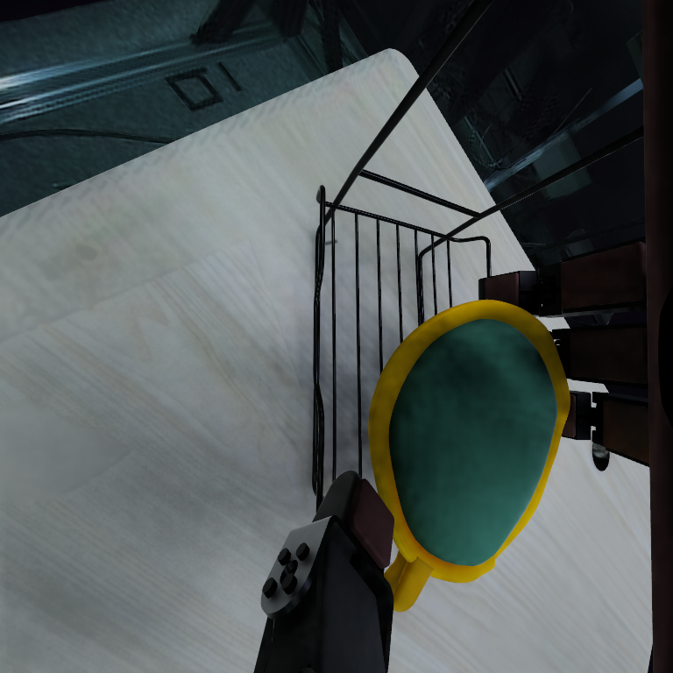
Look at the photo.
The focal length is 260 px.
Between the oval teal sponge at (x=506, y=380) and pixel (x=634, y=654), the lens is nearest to the oval teal sponge at (x=506, y=380).
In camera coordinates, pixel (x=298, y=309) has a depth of 19.2 cm.
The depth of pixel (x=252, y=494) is 16.6 cm.
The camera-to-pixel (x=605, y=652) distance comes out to 31.0 cm.
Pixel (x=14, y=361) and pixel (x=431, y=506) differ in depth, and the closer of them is pixel (x=431, y=506).
